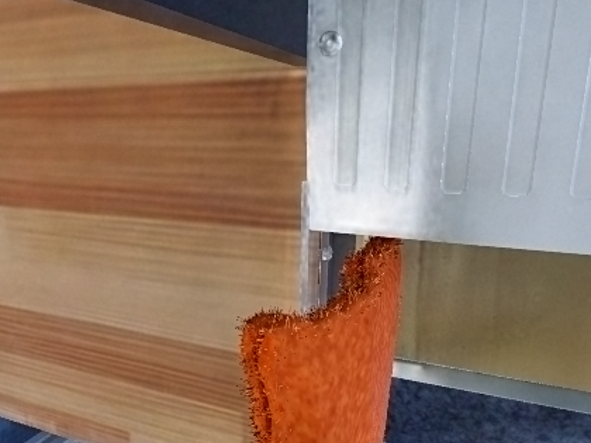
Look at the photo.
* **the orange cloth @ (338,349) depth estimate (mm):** 124
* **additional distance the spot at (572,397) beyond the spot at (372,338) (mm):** 117
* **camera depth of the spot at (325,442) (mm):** 112
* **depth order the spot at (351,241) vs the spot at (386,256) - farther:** spot at (351,241)
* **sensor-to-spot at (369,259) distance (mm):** 162
